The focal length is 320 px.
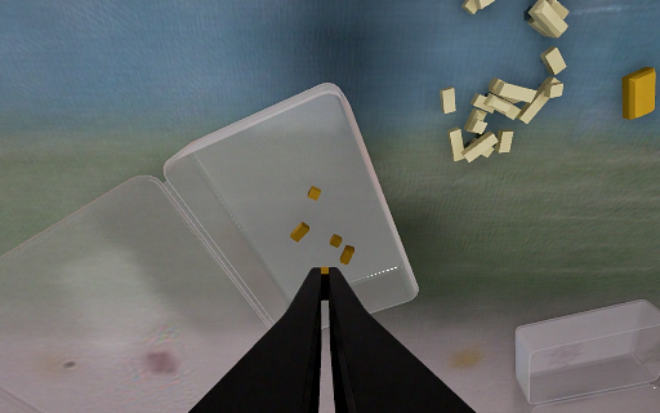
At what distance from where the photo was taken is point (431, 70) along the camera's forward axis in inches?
4.42

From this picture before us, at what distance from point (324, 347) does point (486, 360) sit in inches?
3.94

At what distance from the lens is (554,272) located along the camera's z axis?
0.162 metres

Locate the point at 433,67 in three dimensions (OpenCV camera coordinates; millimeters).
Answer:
(36, -48, 112)

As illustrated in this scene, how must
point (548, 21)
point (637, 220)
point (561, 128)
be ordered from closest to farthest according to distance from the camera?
point (548, 21) → point (561, 128) → point (637, 220)

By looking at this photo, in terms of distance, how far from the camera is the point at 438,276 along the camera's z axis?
161 mm

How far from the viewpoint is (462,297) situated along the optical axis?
0.552 ft

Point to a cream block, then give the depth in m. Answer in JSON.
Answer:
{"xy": [491, 138], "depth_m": 0.117}

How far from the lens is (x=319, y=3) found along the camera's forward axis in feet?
0.332

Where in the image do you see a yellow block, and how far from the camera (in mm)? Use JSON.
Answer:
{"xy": [642, 105], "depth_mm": 116}

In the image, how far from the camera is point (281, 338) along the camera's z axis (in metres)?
0.065

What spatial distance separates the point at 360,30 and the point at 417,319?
0.143 metres

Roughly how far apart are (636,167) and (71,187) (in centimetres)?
23.1

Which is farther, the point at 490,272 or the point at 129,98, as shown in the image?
the point at 490,272

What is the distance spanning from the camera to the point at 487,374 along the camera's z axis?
0.203 meters

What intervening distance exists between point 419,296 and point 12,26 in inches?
7.49

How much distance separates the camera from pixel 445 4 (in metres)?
0.103

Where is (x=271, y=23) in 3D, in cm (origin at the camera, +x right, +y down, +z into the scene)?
(-1.9, -5.9, 10.4)

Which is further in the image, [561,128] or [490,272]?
[490,272]
